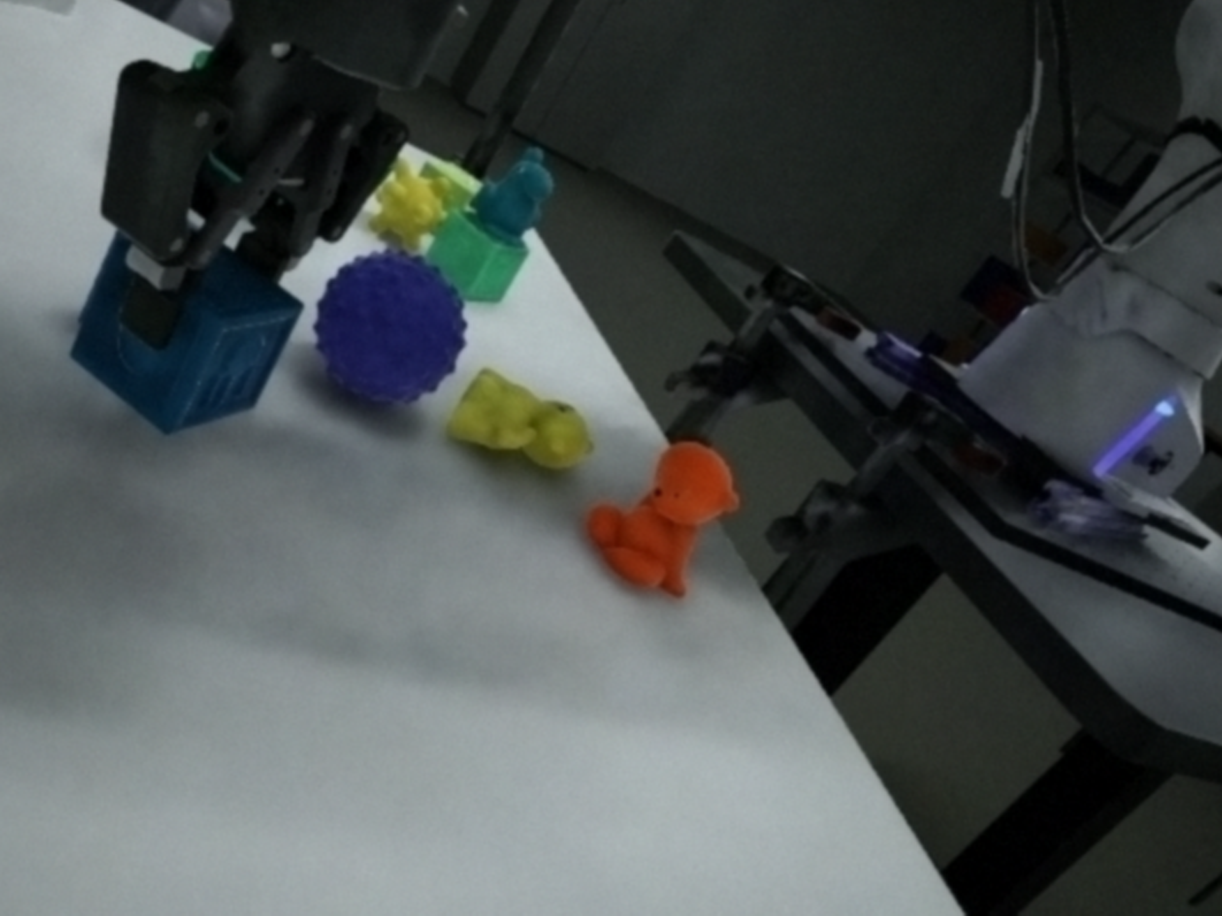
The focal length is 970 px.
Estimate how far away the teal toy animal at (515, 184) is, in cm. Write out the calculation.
Physical size: about 7.6 cm
Opposite edges: (492, 237), (532, 150)
Apparent size = sqrt((532 - 492)^2 + (237 - 150)^2) = 96 px
Distance from the camera = focal length * physical size / apparent size = 970 * 7.6 / 96 = 76.8 cm
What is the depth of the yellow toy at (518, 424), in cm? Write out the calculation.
Physical size: about 8.4 cm
Opposite edges: (462, 398), (584, 455)
Apparent size = sqrt((584 - 462)^2 + (455 - 398)^2) = 135 px
Distance from the camera = focal length * physical size / apparent size = 970 * 8.4 / 135 = 60.4 cm
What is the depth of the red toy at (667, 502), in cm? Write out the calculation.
Physical size: about 8.4 cm
Opposite edges: (623, 577), (701, 445)
Apparent size = sqrt((701 - 623)^2 + (577 - 445)^2) = 153 px
Distance from the camera = focal length * physical size / apparent size = 970 * 8.4 / 153 = 53.3 cm
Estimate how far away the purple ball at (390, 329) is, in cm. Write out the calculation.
Physical size: about 8.0 cm
Opposite edges: (381, 253), (399, 399)
Apparent size = sqrt((399 - 381)^2 + (399 - 253)^2) = 147 px
Distance from the camera = focal length * physical size / apparent size = 970 * 8.0 / 147 = 52.8 cm
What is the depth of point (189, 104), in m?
0.286
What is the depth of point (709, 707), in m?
0.473
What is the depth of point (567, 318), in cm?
88.3
